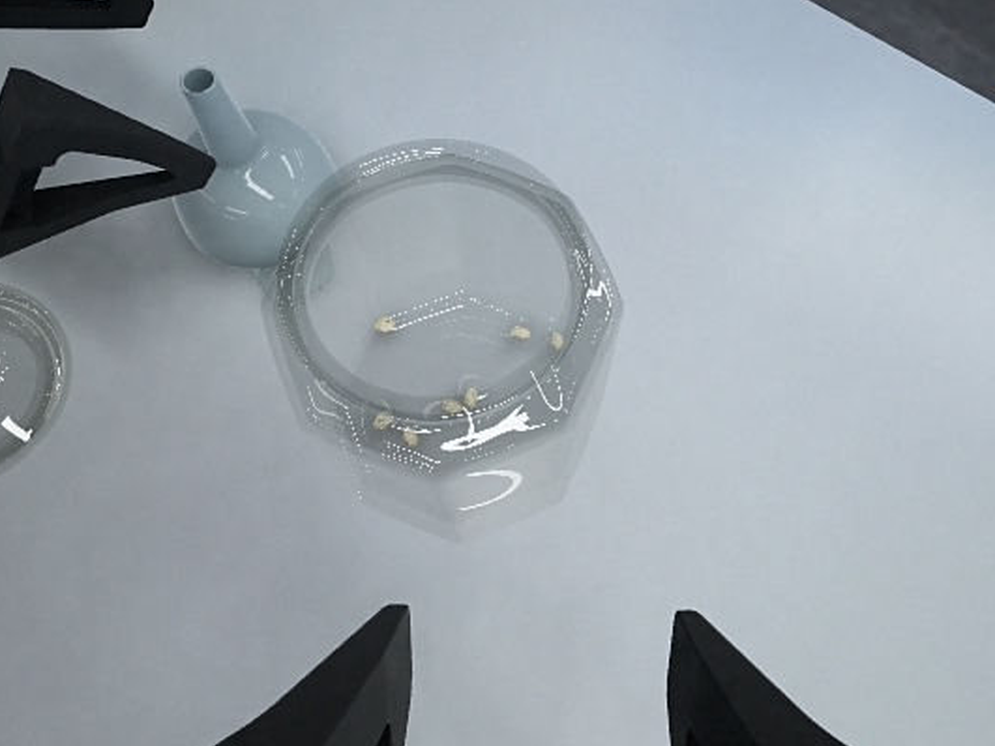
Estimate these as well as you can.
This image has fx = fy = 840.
Determine the axial distance between the fingertips and the surface at <712, 537>. Use inches. Format: JSON Answer: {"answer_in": 8.7}
Move the end effector until it points at the clear jar near <411, 212> — how far in each direction, sideways and vertical (inches)? Format: JSON Use signs: + is left and down. Answer: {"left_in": 2.1, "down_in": -0.2}
Compared with the jaws, is the surface at <712, 537> on the left or the right? Format: JSON Answer: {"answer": "right"}
